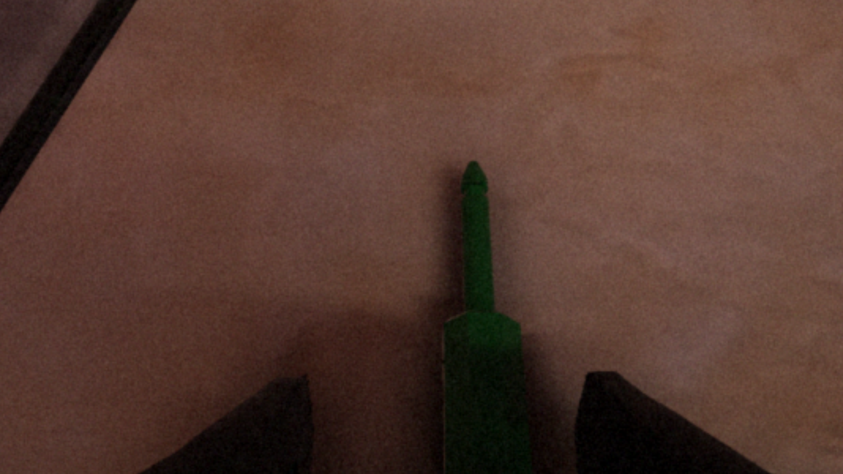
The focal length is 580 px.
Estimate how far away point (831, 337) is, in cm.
11.6
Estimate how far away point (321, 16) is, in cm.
16.6
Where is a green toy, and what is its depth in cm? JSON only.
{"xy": [499, 411], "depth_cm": 9.4}
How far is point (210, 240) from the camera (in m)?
0.13
